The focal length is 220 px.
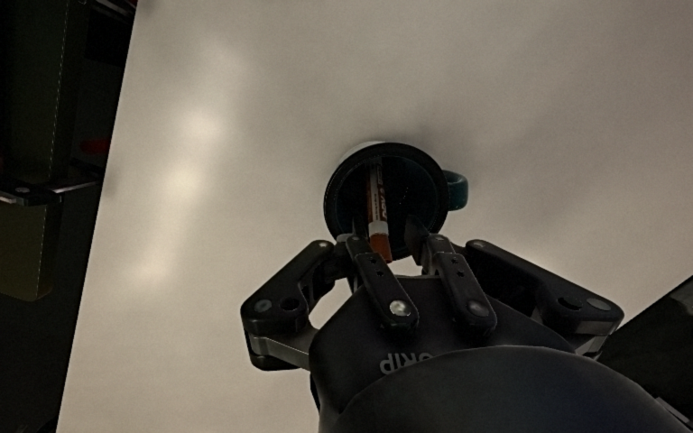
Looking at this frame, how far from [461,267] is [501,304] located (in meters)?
0.018

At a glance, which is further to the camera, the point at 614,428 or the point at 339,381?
the point at 339,381

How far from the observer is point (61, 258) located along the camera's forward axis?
1.264 m

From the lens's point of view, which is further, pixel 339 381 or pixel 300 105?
pixel 300 105

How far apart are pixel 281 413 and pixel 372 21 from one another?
0.634m

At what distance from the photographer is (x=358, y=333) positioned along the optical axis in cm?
7.3

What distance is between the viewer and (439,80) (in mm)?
230

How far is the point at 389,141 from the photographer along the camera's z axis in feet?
0.825

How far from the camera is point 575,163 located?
0.866ft

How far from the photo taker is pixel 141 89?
0.229 metres

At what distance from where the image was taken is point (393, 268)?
0.316 m

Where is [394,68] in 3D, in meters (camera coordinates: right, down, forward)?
(0.049, -0.149, 0.225)

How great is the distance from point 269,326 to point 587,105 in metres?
0.365

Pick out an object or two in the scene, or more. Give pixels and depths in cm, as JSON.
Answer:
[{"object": "marker", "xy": [377, 206], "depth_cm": 20.2}]

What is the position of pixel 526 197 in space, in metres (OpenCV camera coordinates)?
(0.224, -0.024, 0.279)

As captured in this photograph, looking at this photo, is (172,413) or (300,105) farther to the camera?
(172,413)

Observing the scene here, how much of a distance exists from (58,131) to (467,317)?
389 mm

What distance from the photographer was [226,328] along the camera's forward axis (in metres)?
0.354
